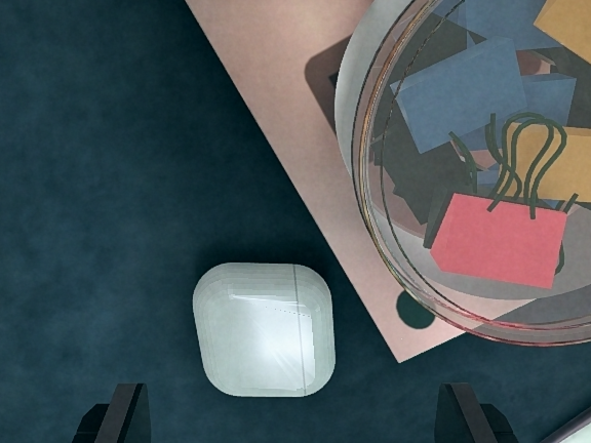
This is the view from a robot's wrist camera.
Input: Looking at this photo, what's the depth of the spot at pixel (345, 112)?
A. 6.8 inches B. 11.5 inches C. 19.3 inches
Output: A
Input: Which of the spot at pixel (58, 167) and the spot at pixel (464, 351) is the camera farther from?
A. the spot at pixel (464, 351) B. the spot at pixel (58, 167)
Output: A
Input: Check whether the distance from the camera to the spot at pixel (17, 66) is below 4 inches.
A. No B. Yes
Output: A
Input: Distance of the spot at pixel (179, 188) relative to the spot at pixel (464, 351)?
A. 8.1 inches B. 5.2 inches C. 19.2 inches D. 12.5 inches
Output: B
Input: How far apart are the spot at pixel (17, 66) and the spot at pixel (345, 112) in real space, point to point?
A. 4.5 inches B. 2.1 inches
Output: A
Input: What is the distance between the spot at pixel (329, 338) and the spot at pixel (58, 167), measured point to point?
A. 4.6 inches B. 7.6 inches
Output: A
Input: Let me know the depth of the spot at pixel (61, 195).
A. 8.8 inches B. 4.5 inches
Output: A
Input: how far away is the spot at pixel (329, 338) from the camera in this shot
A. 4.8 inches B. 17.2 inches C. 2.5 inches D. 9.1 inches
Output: D
